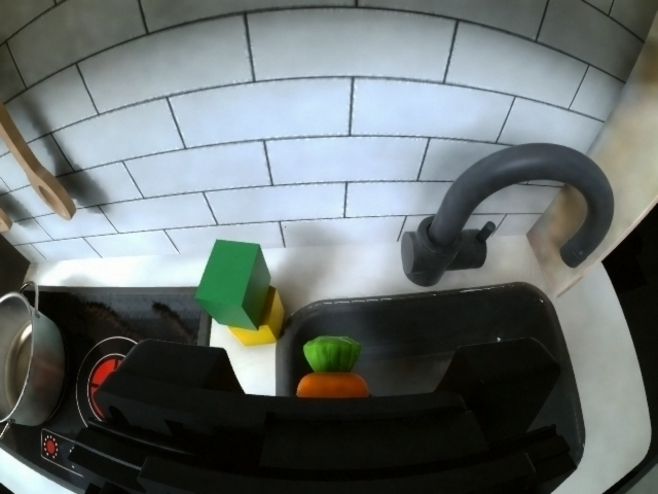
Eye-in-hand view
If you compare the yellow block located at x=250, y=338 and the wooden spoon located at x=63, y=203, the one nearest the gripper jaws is the yellow block.
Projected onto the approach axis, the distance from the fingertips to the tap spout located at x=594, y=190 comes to 1.1 cm.
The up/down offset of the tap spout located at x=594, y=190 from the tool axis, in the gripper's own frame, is 11.7 cm up.
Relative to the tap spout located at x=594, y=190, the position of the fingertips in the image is lower.
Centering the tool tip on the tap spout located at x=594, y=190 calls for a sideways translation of 14.6 cm right.
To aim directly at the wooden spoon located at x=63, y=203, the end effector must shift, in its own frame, up.
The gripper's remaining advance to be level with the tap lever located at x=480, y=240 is 8.3 cm.
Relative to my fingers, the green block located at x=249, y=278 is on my left.
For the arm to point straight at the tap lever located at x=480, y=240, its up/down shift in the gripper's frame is 6.3 cm up.
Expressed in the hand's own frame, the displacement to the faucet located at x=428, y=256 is 6.8 cm right, 5.3 cm up and 7.6 cm forward.
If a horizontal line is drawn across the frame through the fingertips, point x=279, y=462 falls below it.
